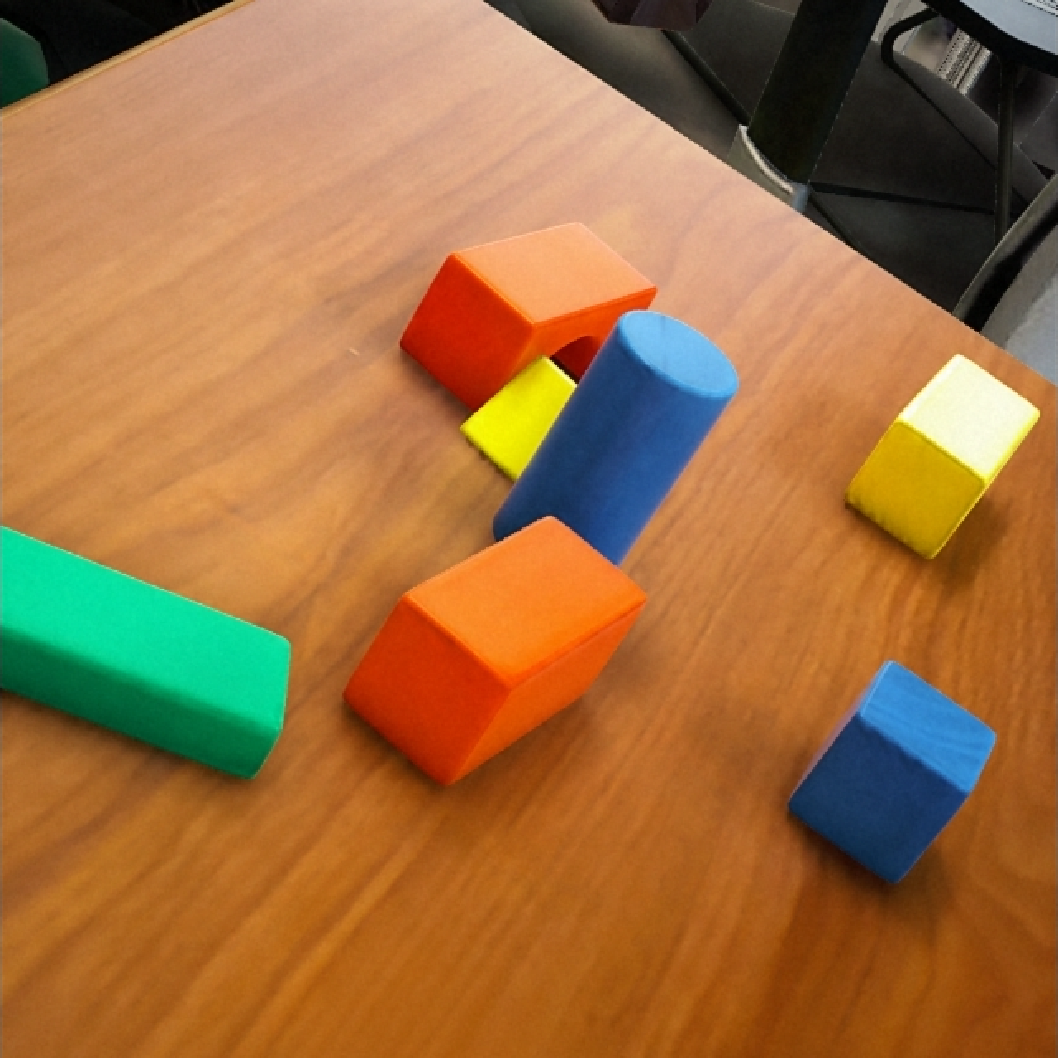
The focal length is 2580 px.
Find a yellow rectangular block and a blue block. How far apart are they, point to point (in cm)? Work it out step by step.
Yellow rectangular block: at (946, 437), depth ≈ 66.9 cm
Blue block: at (924, 774), depth ≈ 54.0 cm
Offset in the image plane ≈ 7.9 cm
Depth offset = 66.9 − 54.0 = 12.9 cm
Total distance = √(offset in the image plane² + depth offset²) = √(7.9² + 12.9²) = 15.1 cm
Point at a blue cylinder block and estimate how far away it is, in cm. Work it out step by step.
Pixel: (635, 432)
Edges: (559, 413), (674, 485)
Apparent size = √((674 − 559)² + (485 − 413)²) = 136 px
Real size ≈ 3.0 cm
Depth = focal length × real size ÷ apparent size = 2580 × 3.0 ÷ 136 = 56.9 cm
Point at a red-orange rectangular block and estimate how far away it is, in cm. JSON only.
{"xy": [457, 698], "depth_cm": 49.6}
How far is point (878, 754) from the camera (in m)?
0.542
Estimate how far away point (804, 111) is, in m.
1.195
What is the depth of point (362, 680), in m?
0.506
